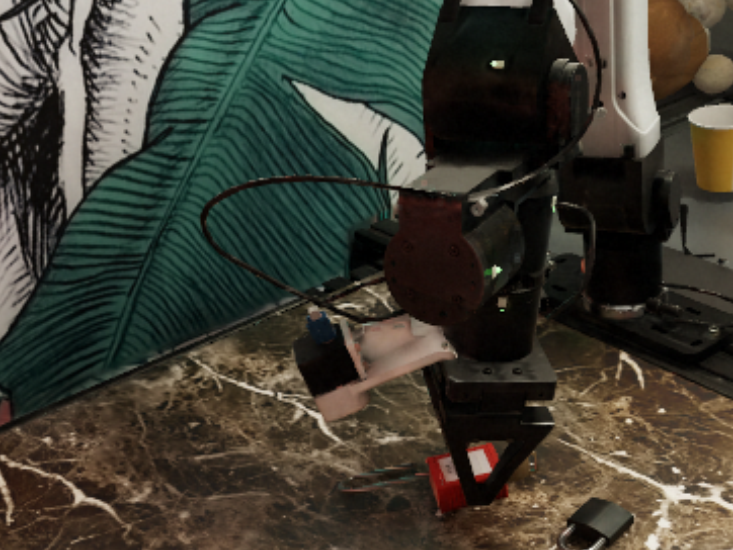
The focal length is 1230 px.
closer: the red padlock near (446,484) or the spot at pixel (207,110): the red padlock near (446,484)
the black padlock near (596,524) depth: 725 mm
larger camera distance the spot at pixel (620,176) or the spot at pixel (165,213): the spot at pixel (165,213)
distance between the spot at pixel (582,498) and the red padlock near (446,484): 88 mm
